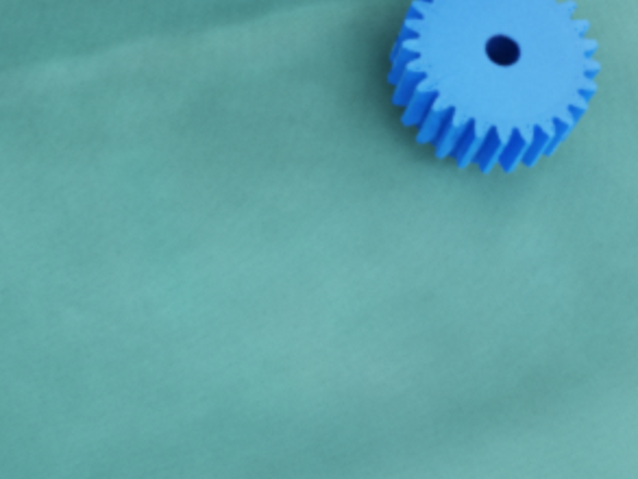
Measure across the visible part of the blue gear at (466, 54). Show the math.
True span ~ 7.9 cm
Edge pixels: (403, 23), (583, 113)
Span in the image = sqrt((583 - 403)**2 + (113 - 23)**2) = 201 px
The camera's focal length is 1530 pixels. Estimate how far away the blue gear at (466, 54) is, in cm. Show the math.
Depth = focal length * true span / span in the image = 1530 * 7.9 / 201 = 60.1 cm
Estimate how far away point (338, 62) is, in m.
0.64
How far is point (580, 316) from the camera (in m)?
0.61
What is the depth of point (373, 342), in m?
0.59
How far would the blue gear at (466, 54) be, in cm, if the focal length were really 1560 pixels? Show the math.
Depth = focal length * true span / span in the image = 1560 * 7.9 / 201 = 61.3 cm
